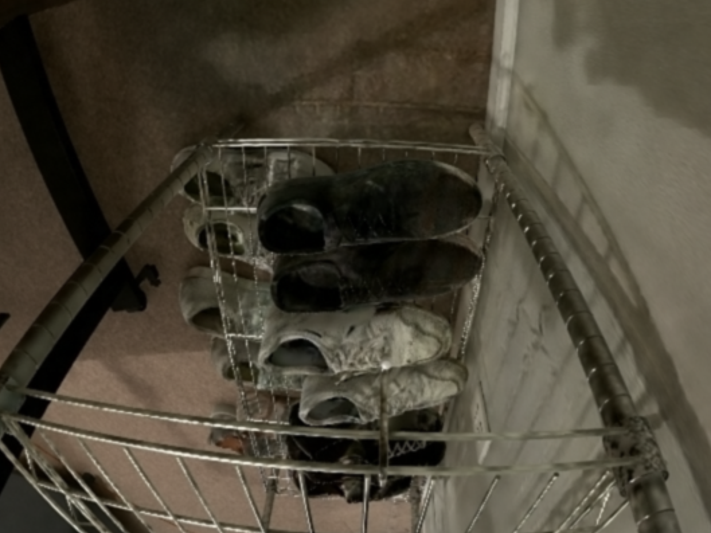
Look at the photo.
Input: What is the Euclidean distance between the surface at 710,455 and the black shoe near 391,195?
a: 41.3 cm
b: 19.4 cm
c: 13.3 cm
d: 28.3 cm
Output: a
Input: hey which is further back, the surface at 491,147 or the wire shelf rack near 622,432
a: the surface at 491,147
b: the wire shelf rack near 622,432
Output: a
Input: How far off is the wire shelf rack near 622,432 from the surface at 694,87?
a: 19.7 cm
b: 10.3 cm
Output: a
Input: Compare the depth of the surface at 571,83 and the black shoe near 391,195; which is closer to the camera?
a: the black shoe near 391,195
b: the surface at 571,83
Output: b
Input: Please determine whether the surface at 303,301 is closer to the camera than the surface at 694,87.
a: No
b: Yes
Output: a
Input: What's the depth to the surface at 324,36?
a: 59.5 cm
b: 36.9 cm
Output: a
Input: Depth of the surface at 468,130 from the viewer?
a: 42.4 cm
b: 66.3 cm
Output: b
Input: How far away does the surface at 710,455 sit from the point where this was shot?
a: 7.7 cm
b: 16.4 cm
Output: b
